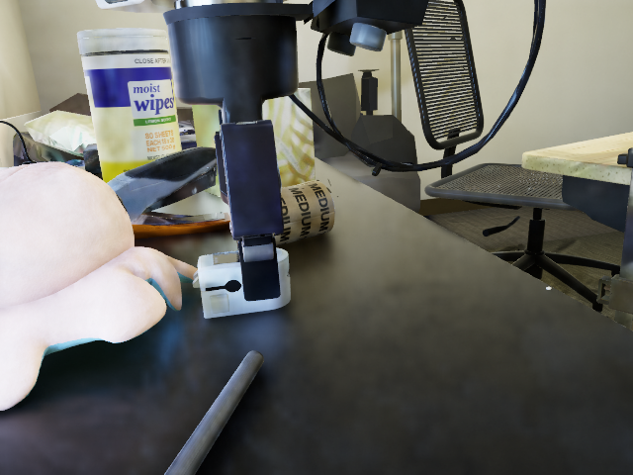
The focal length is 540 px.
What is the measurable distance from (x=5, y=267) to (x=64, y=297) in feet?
0.107

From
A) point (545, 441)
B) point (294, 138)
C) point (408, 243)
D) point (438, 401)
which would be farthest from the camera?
point (294, 138)

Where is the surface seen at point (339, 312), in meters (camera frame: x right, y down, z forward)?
(0.015, 0.048, 0.348)

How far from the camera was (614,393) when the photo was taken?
24.8 centimetres

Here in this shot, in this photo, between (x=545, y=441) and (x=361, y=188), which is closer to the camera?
(x=545, y=441)

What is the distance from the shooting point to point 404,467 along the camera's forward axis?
21.0 cm

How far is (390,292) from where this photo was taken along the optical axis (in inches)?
14.69

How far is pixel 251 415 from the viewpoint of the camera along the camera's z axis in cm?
24.8

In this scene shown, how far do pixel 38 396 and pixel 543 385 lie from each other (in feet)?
0.819

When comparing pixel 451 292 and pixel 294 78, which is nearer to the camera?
pixel 294 78

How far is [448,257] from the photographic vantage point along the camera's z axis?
432 mm

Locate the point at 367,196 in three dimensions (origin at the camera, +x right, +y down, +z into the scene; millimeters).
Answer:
(62, -50, 655)

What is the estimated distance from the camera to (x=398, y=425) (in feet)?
0.771

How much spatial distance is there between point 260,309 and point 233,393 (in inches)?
4.25

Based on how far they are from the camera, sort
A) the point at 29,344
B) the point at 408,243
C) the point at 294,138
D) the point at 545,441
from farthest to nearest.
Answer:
the point at 294,138, the point at 408,243, the point at 29,344, the point at 545,441

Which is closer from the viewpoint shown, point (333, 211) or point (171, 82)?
point (333, 211)

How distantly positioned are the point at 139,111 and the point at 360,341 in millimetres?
488

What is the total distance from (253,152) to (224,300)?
11.4cm

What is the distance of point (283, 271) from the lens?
0.352 m

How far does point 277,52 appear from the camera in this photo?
30.0 cm

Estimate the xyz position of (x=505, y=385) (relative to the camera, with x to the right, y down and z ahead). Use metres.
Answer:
(0.091, 0.071, 0.259)

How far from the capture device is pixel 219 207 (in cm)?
64.6

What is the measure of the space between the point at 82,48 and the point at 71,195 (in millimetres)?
435
